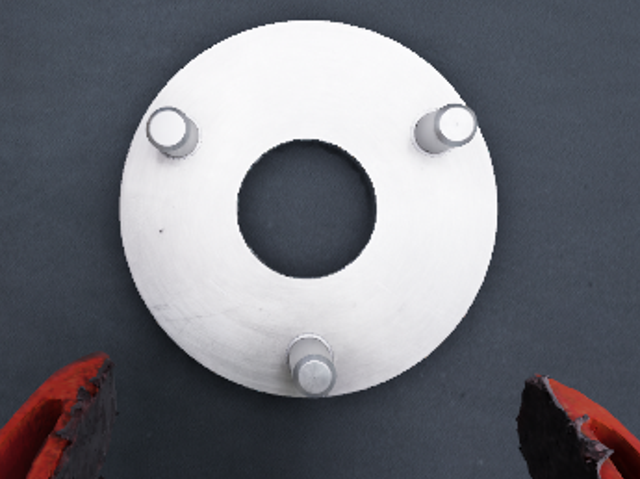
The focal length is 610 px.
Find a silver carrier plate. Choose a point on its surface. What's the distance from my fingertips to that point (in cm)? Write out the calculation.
Where the fingertips would meet: pixel (313, 402), depth ≈ 9.7 cm
Silver carrier plate: pixel (179, 173), depth ≈ 22.4 cm
Forward = object depth - fingertip depth = 22.4 - 9.7 = 12.7 cm
Right of the fingertips ≈ -3.5 cm
Down from the fingertips ≈ -4.1 cm
Total distance = √(forward² + right² + down²) = √(12.7² + (-3.5)² + (-4.1)²) = 13.8 cm
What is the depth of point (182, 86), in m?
0.22
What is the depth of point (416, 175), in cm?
22.1
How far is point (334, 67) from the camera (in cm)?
22.2
